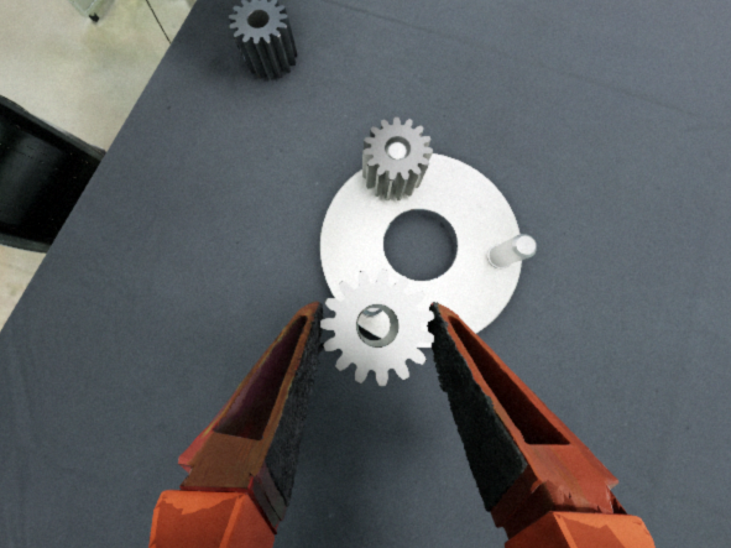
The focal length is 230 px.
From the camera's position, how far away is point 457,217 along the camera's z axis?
0.165 m

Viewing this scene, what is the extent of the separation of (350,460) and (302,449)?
32 millimetres

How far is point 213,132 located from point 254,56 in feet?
0.206

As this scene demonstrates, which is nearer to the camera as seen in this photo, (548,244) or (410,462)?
(410,462)

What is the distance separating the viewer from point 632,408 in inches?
5.94

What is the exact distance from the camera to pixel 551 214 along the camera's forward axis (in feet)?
0.574

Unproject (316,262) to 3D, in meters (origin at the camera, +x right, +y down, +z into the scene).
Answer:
(-0.035, -0.007, 0.165)

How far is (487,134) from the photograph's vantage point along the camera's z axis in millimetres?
186

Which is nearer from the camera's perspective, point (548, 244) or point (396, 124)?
point (396, 124)

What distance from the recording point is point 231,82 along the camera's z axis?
19.2cm

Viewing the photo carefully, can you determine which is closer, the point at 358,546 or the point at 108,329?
the point at 358,546

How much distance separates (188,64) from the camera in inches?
7.65

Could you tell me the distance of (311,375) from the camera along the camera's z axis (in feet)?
0.238

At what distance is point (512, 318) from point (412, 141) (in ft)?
0.436

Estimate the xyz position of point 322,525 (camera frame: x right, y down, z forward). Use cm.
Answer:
(-2.6, 15.5, 13.5)

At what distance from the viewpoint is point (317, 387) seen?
5.90 inches

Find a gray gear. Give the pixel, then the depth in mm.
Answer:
(273, 34), 169 mm

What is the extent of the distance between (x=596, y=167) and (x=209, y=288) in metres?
0.297
